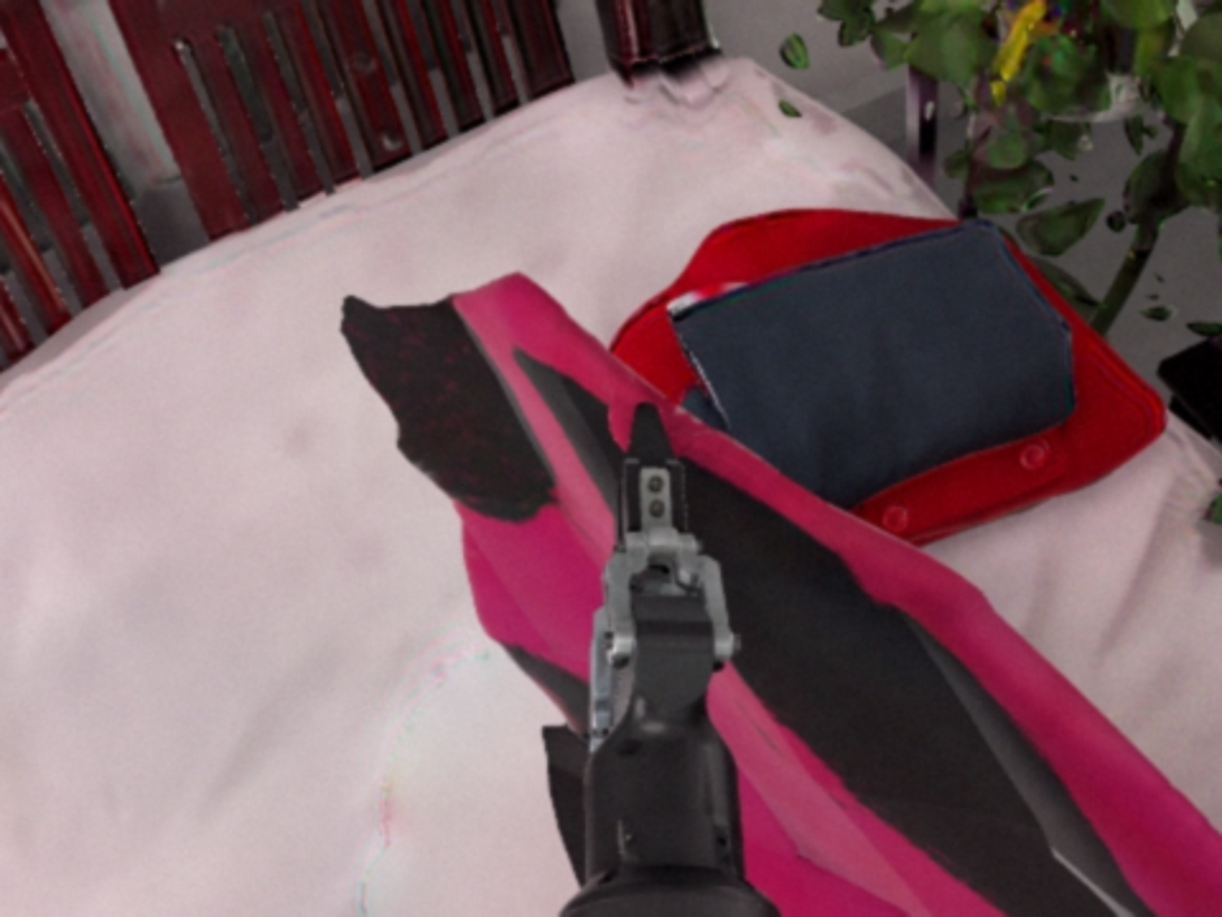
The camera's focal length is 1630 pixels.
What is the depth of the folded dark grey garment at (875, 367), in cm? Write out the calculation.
True size ≈ 20.3 cm
Endpoints: (846, 252), (904, 481)
Size in pixels = √((904 − 846)² + (481 − 252)²) = 236 px
Depth = focal length × true size / size in pixels = 1630 × 20.3 / 236 = 140.2 cm
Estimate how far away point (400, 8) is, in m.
1.686
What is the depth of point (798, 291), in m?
1.360
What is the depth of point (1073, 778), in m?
0.524
